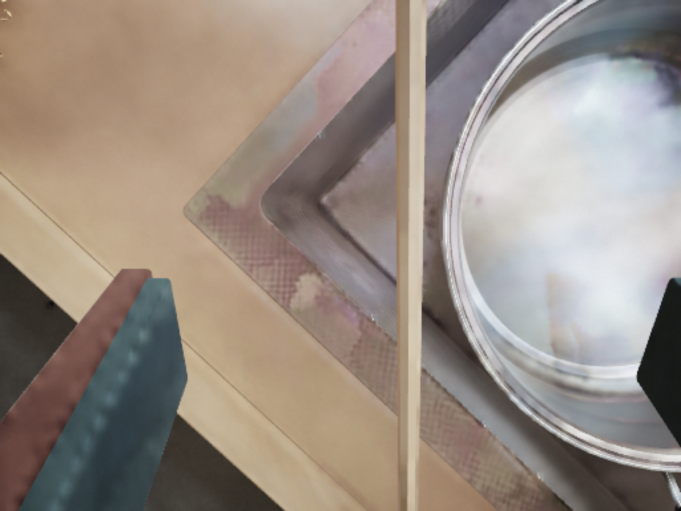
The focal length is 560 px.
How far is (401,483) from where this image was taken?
0.121 meters

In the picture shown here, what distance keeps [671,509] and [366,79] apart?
466mm

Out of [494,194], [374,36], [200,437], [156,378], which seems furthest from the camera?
[200,437]

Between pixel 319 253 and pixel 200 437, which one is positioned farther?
pixel 200 437

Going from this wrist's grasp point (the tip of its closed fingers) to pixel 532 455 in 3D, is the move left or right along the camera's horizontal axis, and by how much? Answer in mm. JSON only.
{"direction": "right", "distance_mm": 97}

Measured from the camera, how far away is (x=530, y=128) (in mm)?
451

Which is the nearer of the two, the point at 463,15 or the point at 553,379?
the point at 463,15

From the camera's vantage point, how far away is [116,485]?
60 mm

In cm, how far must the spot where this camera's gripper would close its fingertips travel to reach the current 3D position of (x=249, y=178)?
18.2

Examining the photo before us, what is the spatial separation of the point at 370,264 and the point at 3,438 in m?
0.408

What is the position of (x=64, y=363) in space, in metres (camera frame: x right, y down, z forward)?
(-0.031, 0.012, 0.062)

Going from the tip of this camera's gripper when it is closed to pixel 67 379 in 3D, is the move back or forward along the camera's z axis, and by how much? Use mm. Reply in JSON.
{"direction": "back", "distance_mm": 33}

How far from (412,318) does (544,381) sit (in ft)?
1.256

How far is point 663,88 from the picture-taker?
447mm

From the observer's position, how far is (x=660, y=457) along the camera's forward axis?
36.4 cm

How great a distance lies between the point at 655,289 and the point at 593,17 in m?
0.224

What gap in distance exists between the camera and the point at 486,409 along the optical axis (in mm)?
319

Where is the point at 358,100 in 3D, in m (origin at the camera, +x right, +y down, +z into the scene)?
(0.009, -0.076, 0.275)

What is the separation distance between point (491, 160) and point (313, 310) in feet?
0.826

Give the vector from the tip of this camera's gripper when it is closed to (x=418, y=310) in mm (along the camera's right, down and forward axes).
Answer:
(5, 5, 24)

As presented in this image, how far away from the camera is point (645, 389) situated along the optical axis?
3.39 inches

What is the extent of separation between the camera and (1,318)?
2.158ft

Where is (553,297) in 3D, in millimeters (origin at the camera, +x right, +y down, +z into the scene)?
(176, 35, 464)

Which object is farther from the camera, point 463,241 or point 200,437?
point 200,437

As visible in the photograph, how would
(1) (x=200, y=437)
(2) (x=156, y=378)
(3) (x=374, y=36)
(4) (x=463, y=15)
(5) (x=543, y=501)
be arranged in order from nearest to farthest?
(2) (x=156, y=378) < (3) (x=374, y=36) < (5) (x=543, y=501) < (4) (x=463, y=15) < (1) (x=200, y=437)

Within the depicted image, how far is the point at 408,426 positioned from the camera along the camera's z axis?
11.9 cm

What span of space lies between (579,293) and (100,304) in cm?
45.3
